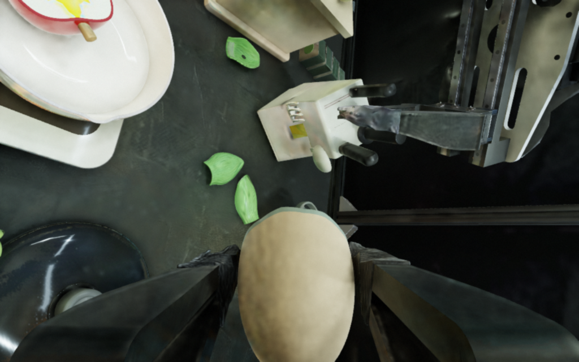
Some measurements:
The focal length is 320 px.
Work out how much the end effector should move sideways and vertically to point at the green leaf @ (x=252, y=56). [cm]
Approximately 5.0 centimeters to the left and 7.8 centimeters up.
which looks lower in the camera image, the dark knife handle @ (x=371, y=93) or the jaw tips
In the camera image, the jaw tips appear lower than the dark knife handle @ (x=371, y=93).
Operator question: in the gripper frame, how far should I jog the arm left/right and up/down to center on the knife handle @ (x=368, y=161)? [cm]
The in-plane displacement from the gripper axis to the knife handle @ (x=368, y=161) amounts to 7.5 centimeters to the right and 1.8 centimeters down.
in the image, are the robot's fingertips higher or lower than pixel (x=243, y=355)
The robot's fingertips are higher in the image.
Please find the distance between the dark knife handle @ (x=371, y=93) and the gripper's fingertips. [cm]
I'd put it at 23.6 centimeters.
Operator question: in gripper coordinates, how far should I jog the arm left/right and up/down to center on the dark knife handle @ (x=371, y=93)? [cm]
In the tool frame, pointing the fingers straight at the dark knife handle @ (x=371, y=93) calls for a shift of 8.0 centimeters to the right and 4.4 centimeters up.
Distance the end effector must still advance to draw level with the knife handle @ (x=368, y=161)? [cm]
Roughly 18.5 centimeters ahead of the tips.
